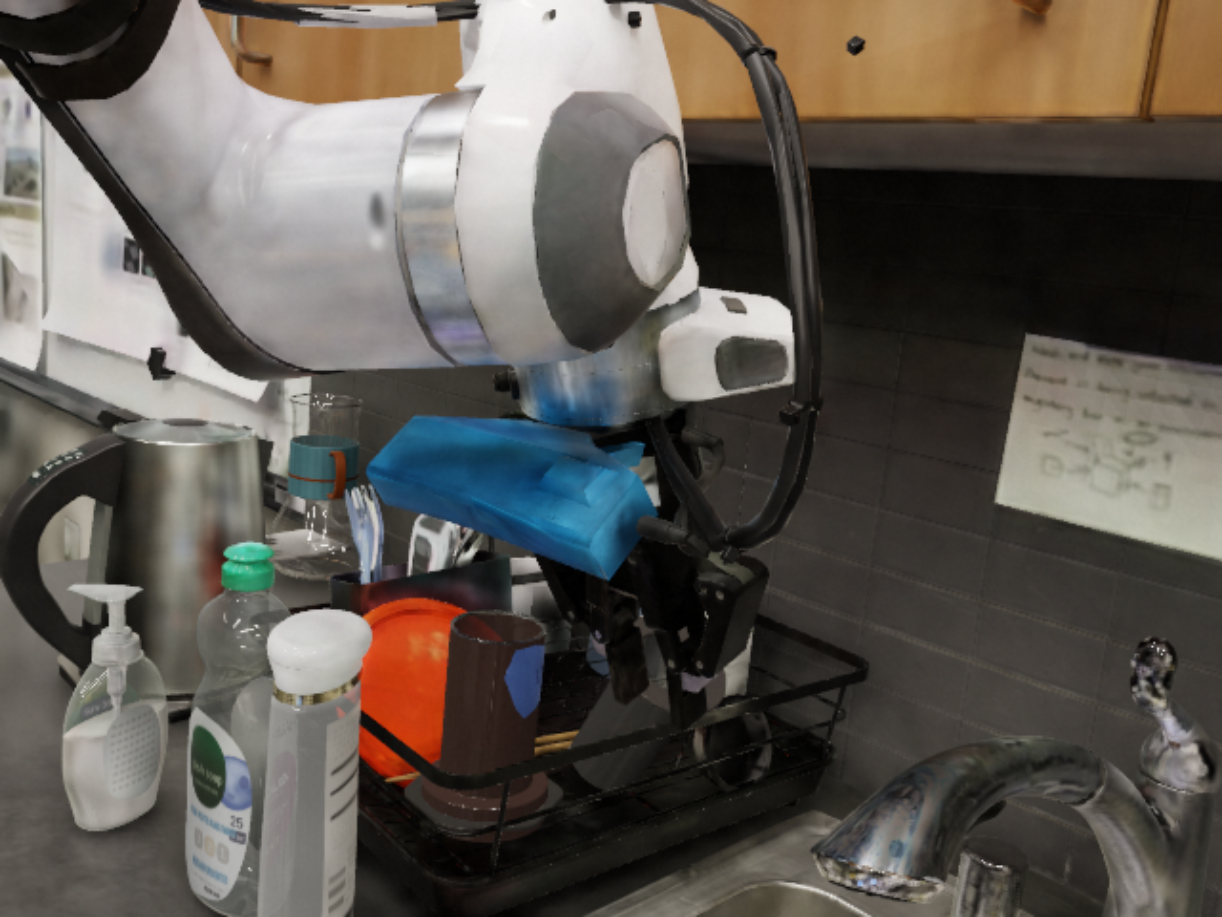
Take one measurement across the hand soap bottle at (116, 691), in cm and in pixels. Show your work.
Real size: about 17.1 cm
Endpoints: (111, 828), (120, 585)
Apparent size = sqrt((120 - 111)^2 + (828 - 585)^2) = 243 px
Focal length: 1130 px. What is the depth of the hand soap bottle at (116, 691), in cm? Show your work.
Depth = focal length * real size / apparent size = 1130 * 17.1 / 243 = 79.5 cm
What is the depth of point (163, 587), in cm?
93.8
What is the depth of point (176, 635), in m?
0.946
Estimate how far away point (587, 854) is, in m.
0.741
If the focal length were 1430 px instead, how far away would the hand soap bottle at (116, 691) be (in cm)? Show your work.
Depth = focal length * real size / apparent size = 1430 * 17.1 / 243 = 100.6 cm
